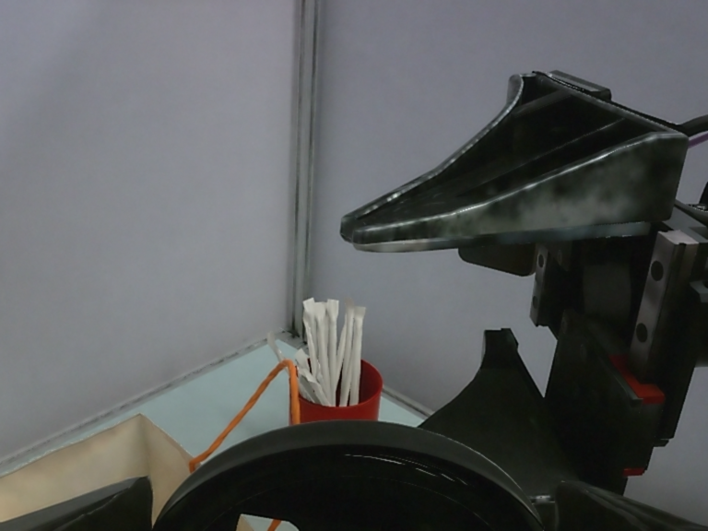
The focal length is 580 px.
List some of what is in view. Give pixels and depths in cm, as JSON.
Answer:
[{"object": "wrapped straw", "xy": [349, 320], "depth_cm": 69.5}]

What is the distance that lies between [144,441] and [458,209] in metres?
0.35

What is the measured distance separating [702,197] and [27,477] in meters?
0.39

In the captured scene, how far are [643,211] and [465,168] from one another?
5.2 cm

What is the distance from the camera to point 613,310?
0.660 ft

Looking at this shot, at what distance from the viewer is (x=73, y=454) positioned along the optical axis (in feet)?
1.23

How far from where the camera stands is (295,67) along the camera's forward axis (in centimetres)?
89.7

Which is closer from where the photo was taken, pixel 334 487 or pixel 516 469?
pixel 334 487

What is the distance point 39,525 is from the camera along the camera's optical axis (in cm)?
8.3

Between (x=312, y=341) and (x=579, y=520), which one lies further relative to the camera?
(x=312, y=341)

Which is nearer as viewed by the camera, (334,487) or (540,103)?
(334,487)

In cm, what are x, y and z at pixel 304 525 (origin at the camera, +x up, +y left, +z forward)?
(-6.0, 1.1, 13.3)

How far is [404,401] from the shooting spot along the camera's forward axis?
2.983ft

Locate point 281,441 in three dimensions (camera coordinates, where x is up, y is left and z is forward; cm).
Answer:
(-3.3, 1.4, 10.9)

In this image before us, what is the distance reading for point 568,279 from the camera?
24.2 centimetres

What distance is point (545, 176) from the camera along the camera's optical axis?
0.440ft

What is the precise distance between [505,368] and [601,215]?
0.12 meters

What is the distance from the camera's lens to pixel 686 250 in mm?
151
